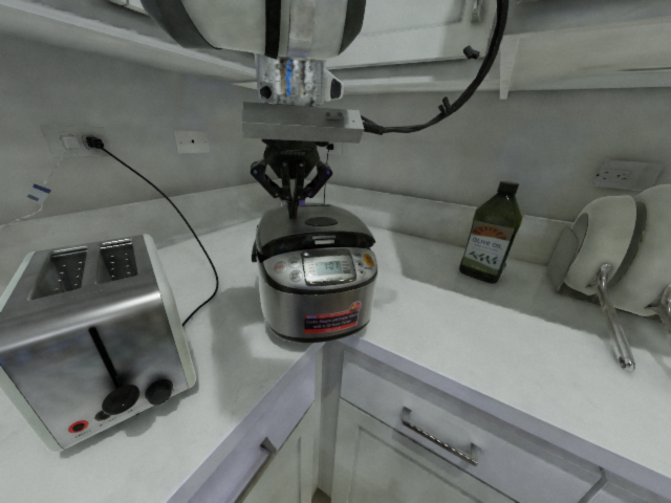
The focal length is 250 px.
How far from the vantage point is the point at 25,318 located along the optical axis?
24.4 cm

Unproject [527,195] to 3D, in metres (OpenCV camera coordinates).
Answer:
(0.625, -0.182, 0.816)

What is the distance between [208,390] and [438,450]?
18.89 inches

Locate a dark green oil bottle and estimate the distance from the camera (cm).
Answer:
(501,220), 65.4 cm

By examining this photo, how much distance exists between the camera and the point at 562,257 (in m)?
0.714

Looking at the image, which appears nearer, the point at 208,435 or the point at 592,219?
the point at 208,435

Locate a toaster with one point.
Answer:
[114,310]

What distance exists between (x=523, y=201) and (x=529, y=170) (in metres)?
0.099

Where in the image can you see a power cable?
[99, 145]

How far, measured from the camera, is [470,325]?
55.2 centimetres

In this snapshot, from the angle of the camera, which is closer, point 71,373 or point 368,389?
point 71,373

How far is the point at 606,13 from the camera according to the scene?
0.874 feet

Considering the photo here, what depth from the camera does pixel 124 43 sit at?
1.657 feet

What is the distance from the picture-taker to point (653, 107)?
24.71 inches

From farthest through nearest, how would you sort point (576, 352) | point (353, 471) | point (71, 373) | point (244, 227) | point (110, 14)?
1. point (244, 227)
2. point (353, 471)
3. point (576, 352)
4. point (110, 14)
5. point (71, 373)

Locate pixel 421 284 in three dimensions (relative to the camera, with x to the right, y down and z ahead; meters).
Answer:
(0.240, 0.092, 0.698)

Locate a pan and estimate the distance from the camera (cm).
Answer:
(601, 233), 56.9 cm

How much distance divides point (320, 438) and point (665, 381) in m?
0.812

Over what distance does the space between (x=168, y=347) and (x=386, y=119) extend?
981 millimetres

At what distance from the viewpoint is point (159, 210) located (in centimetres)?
78.9

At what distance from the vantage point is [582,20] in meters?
0.276
